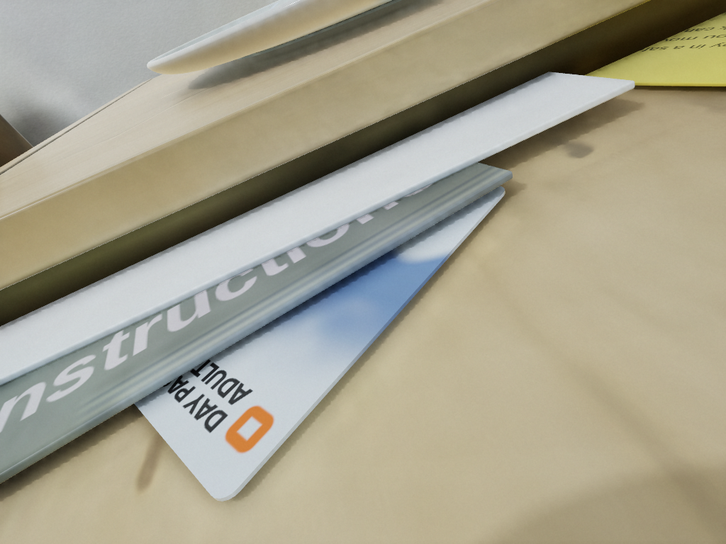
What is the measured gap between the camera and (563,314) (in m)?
0.068

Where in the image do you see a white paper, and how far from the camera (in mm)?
(421, 161), 114 mm

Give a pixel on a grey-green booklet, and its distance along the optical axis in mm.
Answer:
[49,409], 87 mm

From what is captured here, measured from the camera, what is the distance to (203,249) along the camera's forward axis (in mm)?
122

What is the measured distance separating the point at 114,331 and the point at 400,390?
0.077 meters

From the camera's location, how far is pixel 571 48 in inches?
5.25

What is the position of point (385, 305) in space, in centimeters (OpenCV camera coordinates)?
(0.4, 0.6, 8.1)

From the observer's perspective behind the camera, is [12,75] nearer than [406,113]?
No

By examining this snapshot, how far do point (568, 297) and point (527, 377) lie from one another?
0.057ft

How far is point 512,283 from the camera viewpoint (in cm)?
7.7

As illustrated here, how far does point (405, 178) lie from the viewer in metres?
0.110

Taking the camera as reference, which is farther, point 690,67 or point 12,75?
point 12,75

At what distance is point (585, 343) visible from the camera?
0.203ft

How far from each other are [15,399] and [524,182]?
0.423 feet

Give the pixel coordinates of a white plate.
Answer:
(288, 19)

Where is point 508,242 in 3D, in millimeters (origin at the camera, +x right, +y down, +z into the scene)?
(30, -6, 87)

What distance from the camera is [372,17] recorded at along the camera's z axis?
0.185m

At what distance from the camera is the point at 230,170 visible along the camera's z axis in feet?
0.391

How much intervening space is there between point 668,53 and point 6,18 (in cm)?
87.1

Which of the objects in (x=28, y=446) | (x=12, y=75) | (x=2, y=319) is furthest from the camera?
(x=12, y=75)
